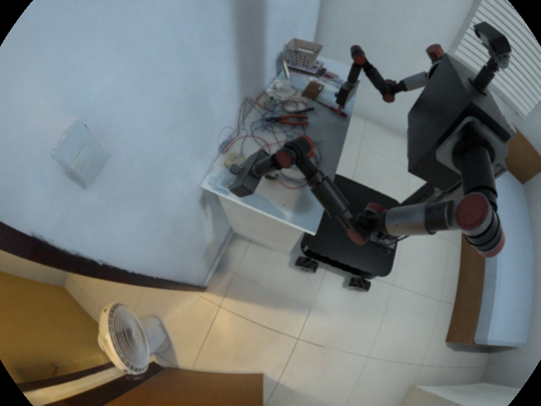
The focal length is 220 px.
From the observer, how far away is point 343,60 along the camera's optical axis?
1609mm

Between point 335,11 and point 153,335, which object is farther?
point 335,11

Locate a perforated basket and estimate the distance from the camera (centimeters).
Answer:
(294, 58), 104.0 centimeters

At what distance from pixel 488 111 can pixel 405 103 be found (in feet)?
5.92

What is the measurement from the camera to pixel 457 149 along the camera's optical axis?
34.4cm

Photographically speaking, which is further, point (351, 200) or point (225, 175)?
point (351, 200)

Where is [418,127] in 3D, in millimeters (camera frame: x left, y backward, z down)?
(-462, -532, -236)

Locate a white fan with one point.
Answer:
[128,337]

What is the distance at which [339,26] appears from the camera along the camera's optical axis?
51.85 inches

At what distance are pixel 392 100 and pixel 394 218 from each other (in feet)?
2.44

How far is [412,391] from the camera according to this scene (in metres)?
0.94

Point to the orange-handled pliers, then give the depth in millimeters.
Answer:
(280, 120), 918 millimeters

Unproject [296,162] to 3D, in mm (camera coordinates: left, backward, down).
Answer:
(-63, -520, -99)

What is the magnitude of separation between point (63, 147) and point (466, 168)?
748 mm

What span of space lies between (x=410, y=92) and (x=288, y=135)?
62.40 inches

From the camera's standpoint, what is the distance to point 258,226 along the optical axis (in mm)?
1132

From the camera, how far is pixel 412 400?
880mm

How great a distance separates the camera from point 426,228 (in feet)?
1.10

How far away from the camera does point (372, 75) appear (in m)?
0.73

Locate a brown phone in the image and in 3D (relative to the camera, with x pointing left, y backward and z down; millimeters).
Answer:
[309,93], at (-206, -1020, -576)
